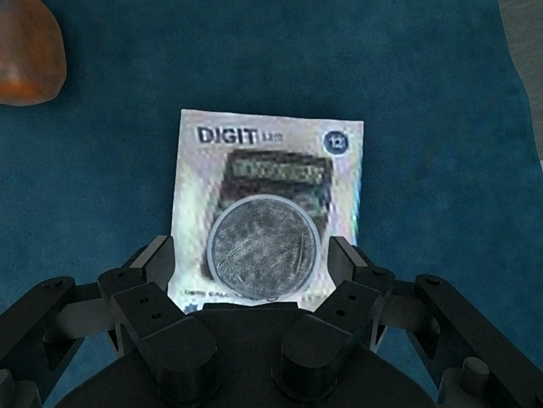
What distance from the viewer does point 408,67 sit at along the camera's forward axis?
214 millimetres

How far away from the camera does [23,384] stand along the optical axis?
0.065 meters

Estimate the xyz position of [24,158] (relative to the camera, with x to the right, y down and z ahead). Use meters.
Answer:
(-0.184, -0.034, 0.199)

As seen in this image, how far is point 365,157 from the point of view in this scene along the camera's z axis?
0.214 meters

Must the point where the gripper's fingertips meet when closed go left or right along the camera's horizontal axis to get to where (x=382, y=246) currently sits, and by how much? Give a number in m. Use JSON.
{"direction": "right", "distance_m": 0.100}

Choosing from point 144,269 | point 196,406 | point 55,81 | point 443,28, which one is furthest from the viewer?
point 443,28

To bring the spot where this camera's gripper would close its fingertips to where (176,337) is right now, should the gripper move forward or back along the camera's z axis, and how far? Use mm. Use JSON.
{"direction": "back", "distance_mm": 94}

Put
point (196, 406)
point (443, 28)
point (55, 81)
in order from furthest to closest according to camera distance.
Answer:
point (443, 28) > point (55, 81) > point (196, 406)

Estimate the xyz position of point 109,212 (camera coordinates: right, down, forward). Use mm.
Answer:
(-124, 7, 204)

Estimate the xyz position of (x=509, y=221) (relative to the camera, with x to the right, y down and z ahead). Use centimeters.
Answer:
(19.8, 1.4, 22.3)

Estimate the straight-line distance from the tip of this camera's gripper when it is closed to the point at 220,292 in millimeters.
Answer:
47

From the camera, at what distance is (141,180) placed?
0.672 ft

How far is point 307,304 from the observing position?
183 millimetres

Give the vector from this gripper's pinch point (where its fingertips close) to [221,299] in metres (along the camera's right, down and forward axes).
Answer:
(-0.023, 0.038, 0.024)

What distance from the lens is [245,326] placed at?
0.077 metres

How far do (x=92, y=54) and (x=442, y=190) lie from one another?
0.955ft

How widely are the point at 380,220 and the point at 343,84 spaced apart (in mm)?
112

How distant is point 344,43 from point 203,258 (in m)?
0.194

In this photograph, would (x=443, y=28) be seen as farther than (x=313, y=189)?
Yes

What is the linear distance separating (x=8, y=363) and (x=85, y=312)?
0.094ft

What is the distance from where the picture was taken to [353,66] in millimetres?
211

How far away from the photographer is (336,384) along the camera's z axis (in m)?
0.060

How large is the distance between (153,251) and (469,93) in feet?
0.852

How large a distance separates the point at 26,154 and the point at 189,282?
15.7cm

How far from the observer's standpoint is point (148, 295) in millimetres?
80

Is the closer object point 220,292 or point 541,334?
point 220,292

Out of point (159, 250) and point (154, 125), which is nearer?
point (159, 250)
